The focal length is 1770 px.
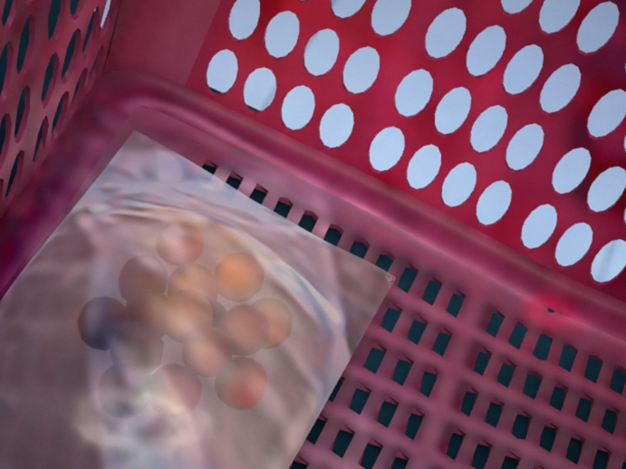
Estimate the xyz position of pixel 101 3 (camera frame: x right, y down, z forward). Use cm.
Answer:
(-7.3, -7.9, 60.6)

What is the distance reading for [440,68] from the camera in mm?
649

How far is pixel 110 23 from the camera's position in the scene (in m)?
0.631

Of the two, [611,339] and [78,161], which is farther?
[611,339]

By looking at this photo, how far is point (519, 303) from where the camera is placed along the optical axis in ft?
2.205

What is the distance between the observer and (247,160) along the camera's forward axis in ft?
2.189

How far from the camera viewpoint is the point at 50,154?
0.625 m

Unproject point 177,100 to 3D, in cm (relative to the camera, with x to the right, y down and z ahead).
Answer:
(-5.2, -5.1, 67.3)

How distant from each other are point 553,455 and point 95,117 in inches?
8.13

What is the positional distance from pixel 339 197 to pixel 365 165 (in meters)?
0.017

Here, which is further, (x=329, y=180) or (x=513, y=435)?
(x=329, y=180)

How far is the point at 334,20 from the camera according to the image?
2.125 feet

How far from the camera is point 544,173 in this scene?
2.171 ft

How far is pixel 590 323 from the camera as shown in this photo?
2.223 feet

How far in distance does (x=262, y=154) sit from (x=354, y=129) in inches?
1.44

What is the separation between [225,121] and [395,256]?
0.084 meters
